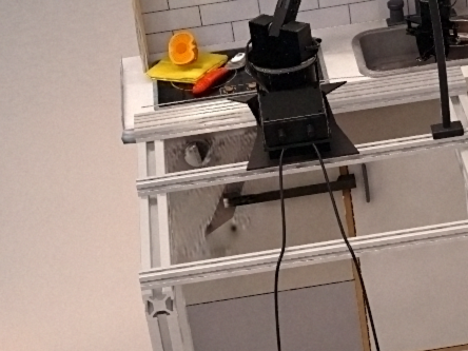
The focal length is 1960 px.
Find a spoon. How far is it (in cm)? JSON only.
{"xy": [200, 86], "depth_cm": 308.1}
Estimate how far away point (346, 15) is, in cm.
325.0
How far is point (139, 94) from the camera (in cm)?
311.7
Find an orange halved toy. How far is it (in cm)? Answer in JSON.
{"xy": [183, 41], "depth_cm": 315.5}
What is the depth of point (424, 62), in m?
3.222
